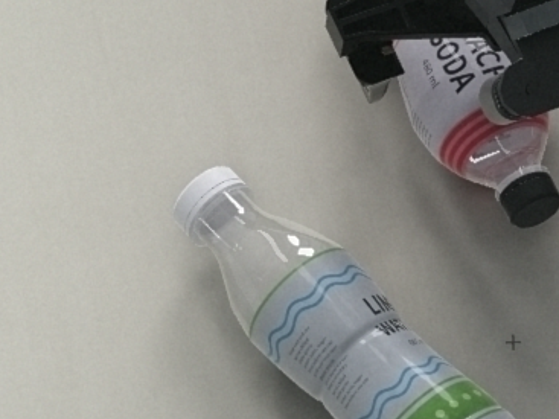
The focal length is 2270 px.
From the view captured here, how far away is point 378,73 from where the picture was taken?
1177mm

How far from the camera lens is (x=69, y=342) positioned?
122.3cm

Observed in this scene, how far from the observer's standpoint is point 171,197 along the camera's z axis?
4.149 ft

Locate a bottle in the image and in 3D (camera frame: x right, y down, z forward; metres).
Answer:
[398,380], at (0.059, 0.085, 1.130)

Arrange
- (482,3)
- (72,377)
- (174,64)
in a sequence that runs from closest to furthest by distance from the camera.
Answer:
(482,3), (72,377), (174,64)

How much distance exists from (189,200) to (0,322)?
125 millimetres

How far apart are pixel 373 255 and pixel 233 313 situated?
8.4 cm

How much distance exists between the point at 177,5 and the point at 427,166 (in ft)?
0.597

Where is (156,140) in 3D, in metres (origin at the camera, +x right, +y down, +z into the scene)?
(-0.070, -0.039, 1.283)

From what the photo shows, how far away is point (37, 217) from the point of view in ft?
4.140

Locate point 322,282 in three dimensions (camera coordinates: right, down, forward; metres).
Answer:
(0.022, 0.037, 1.157)

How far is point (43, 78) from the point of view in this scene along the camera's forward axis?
51.46 inches

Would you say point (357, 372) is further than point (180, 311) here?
No

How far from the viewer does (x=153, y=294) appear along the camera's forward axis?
1.235 metres

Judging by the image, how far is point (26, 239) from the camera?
4.118ft

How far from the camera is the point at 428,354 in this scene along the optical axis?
114.7 cm

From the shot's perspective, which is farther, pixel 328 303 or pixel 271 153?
pixel 271 153

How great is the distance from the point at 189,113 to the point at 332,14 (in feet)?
0.518
